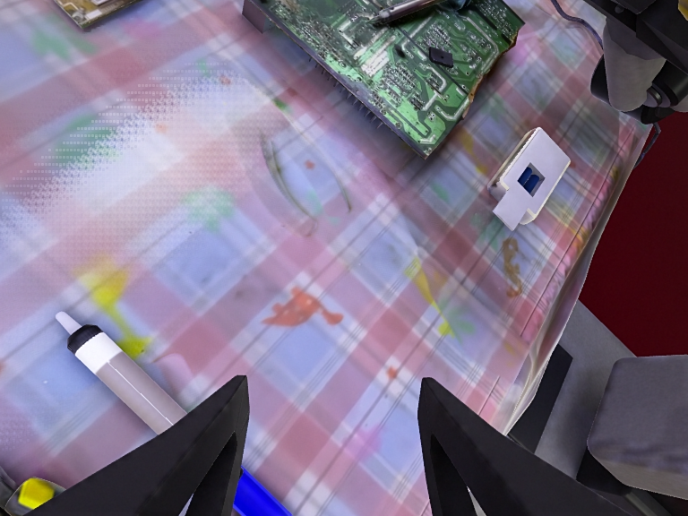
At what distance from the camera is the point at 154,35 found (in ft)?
1.090

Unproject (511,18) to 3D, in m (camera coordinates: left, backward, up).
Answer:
(-0.186, -0.445, 0.267)

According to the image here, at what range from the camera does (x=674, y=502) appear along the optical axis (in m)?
0.571

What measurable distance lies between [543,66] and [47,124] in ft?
1.809

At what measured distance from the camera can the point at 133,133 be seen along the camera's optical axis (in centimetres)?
30.4

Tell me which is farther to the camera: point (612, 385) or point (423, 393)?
point (612, 385)

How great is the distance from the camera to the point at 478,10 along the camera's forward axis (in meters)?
0.426

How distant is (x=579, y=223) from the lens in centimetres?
45.1

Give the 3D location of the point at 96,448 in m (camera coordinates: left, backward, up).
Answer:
(0.151, -0.243, -0.116)

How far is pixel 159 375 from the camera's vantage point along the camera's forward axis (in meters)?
0.266

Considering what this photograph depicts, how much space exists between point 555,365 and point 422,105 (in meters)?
0.562

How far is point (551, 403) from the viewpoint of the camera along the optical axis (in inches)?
26.58

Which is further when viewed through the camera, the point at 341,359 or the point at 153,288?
the point at 341,359

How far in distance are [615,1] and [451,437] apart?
216 millimetres

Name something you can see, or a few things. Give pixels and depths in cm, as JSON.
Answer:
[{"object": "black electronic component", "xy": [439, 58], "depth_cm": 37.8}]

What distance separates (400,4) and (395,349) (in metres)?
0.308

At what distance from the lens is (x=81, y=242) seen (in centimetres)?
27.1

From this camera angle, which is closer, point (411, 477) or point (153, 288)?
point (153, 288)
